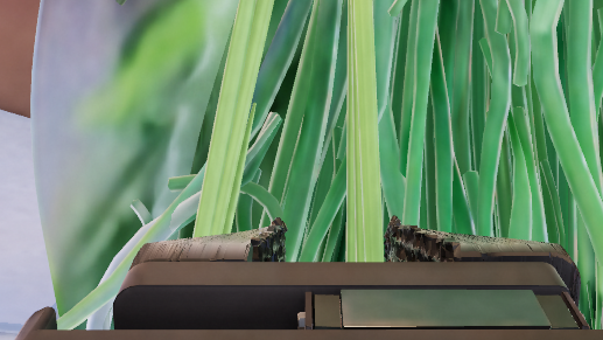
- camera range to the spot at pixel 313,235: 10.1 inches
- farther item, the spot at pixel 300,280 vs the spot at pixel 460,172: the spot at pixel 460,172
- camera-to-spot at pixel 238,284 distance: 4.8 inches
